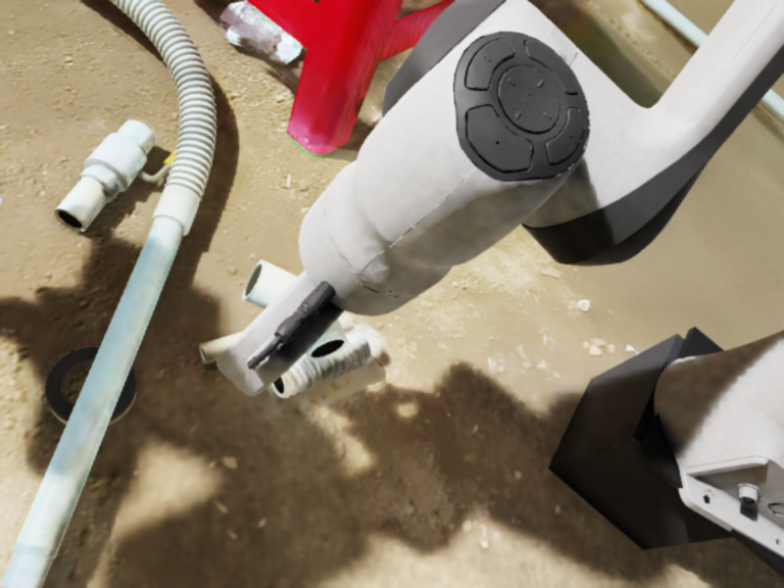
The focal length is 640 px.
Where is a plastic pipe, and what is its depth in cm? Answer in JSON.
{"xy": [186, 201], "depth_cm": 60.5}
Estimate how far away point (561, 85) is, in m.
0.285
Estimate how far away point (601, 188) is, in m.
0.356
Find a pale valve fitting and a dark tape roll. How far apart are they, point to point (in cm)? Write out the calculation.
Pale valve fitting: at (108, 174), depth ~ 59.5 cm
Dark tape roll: at (72, 360), depth ~ 54.2 cm
Difference across the image ~ 16.8 cm
Depth difference = 59.5 - 54.2 = 5.3 cm
Distance = sqrt(difference across the image**2 + depth difference**2) = sqrt(16.8**2 + 5.3**2) = 17.6 cm
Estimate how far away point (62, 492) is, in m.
0.476
